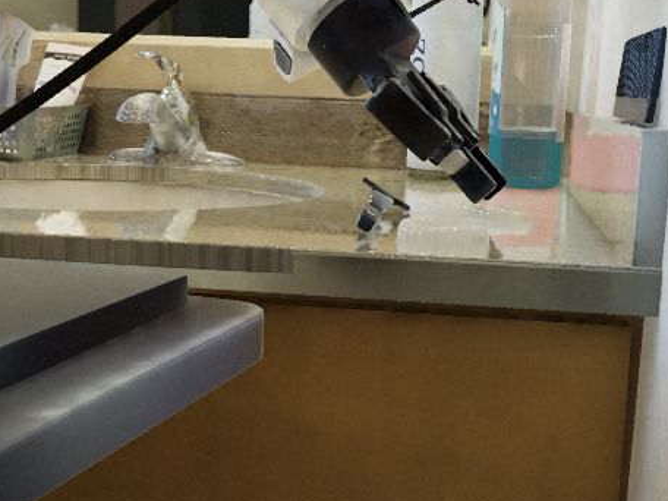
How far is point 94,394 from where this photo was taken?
0.976 feet

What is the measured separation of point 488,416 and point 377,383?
0.072m

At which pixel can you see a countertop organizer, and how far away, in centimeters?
[27,156], 100.6 centimeters

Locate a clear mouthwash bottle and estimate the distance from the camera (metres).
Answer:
(514,91), 0.910 metres

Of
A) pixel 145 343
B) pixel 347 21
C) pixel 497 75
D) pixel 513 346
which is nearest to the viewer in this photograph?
pixel 145 343

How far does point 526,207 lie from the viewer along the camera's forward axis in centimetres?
78.0

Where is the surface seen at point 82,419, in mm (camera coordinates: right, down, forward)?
(-76, 51, 289)

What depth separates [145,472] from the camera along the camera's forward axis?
0.620 metres

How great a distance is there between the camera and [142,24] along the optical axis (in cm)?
17.8

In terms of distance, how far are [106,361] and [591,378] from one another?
33.1 cm

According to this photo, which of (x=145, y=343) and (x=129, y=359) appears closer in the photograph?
(x=129, y=359)

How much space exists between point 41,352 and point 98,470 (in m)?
0.331

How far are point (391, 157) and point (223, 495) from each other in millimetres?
560

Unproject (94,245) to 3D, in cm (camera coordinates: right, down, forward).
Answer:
(-14.5, -0.3, 57.3)

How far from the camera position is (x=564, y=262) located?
1.751 ft

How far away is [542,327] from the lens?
0.563m

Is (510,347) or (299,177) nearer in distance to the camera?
(510,347)

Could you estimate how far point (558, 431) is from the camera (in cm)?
57.2

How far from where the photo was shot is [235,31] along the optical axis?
3.627 feet
